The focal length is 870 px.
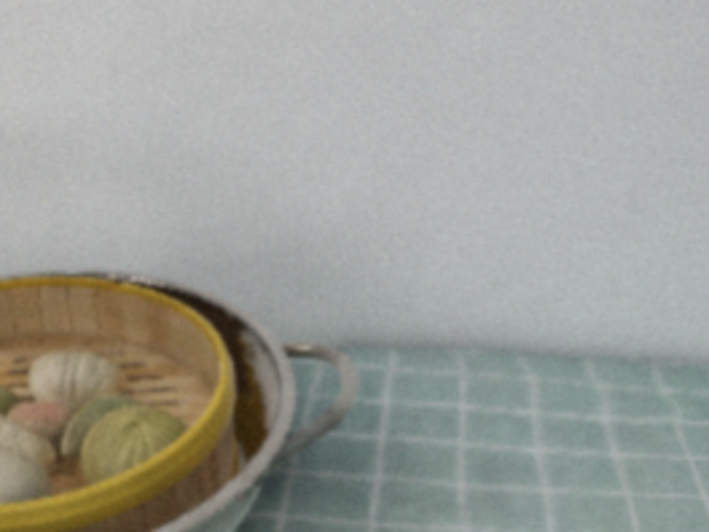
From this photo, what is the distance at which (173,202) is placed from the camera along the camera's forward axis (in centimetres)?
57.7

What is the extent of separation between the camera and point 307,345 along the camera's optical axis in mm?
447

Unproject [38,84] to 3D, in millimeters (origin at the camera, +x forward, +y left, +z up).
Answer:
(546, 209, 122)

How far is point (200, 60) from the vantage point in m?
0.537

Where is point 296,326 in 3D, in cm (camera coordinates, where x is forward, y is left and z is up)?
(61.1, 4.1, -4.2)

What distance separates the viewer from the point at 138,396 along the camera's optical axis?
45.9 cm

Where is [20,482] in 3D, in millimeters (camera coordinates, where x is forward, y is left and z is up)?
(325, 135, -86)

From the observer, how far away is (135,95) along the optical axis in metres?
0.548

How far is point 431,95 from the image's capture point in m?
0.541

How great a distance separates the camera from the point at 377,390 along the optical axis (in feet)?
1.827

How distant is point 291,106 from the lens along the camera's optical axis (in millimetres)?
547

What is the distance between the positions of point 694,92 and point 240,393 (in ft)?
1.123

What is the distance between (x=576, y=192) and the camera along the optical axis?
22.12 inches
